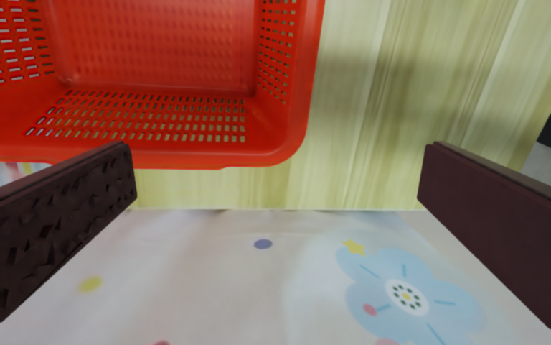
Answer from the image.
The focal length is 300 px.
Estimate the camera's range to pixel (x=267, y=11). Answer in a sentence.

It's about 10.7 inches away.

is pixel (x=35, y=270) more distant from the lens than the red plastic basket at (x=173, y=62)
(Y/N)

N

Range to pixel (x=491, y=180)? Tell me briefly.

Approximately 2.6 inches.

